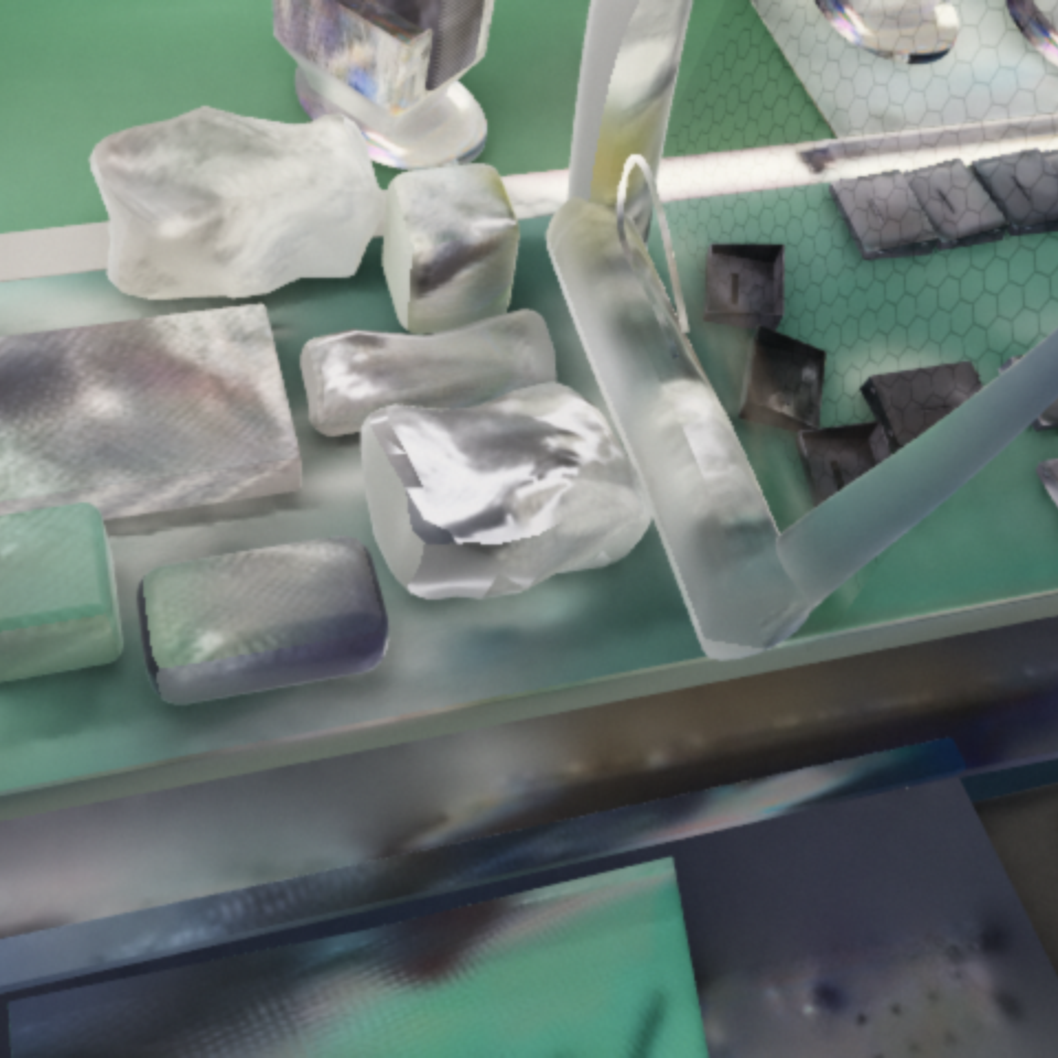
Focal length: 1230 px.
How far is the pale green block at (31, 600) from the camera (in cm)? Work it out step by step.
Physical size ~ 9.1 cm
Endpoints: (18, 511), (43, 674)
Size in pixels = sqrt((43 - 18)**2 + (674 - 511)**2) = 165 px
Distance from the camera = focal length * physical size / size in pixels = 1230 * 9.1 / 165 = 67.8 cm
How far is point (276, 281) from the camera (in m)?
0.841
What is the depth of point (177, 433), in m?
0.750
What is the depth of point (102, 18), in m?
1.028
